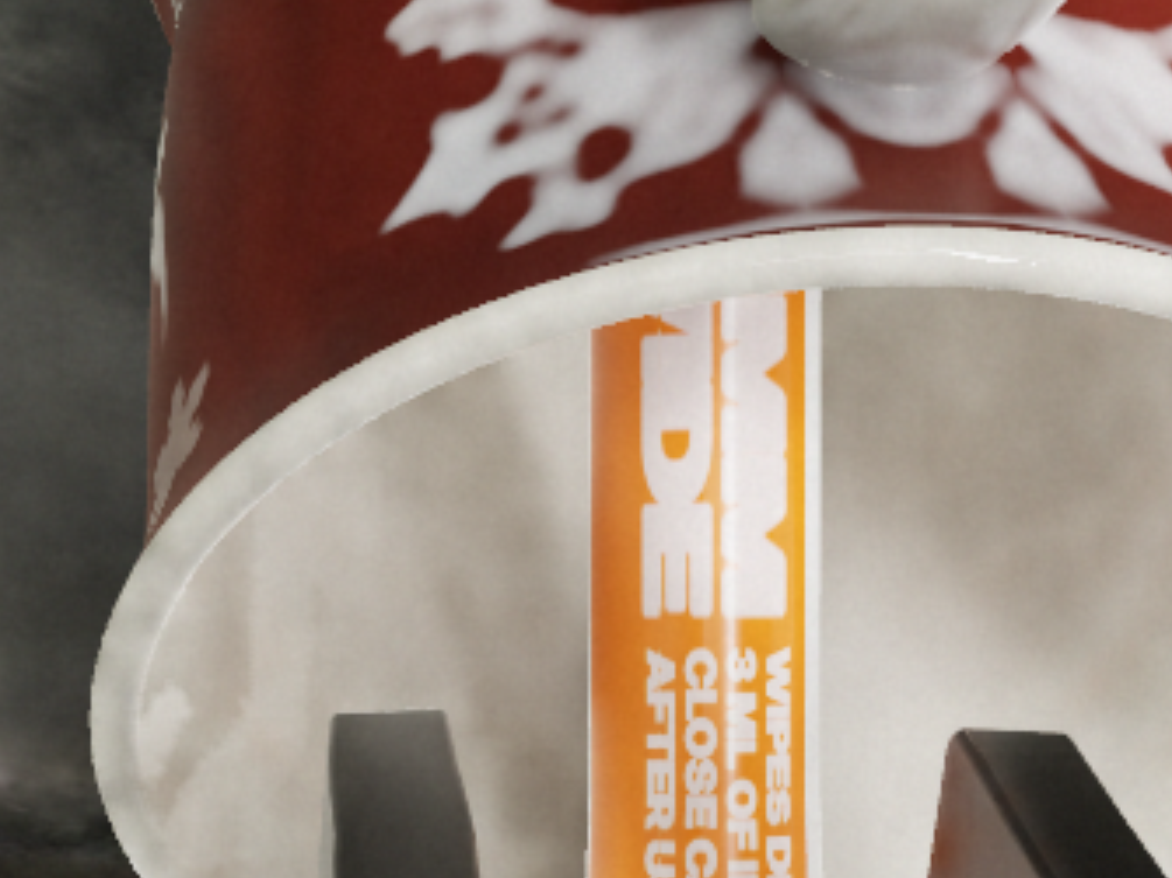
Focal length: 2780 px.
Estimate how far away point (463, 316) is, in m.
0.153
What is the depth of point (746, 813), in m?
0.200
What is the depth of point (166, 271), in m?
0.195
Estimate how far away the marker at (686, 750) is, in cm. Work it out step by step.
Real size ≈ 1.7 cm
Edge pixels: (587, 750), (817, 750)
Size in pixels = 817 - 587 = 230 px
Distance = focal length × real size / size in pixels = 2780 × 1.7 / 230 = 20.5 cm
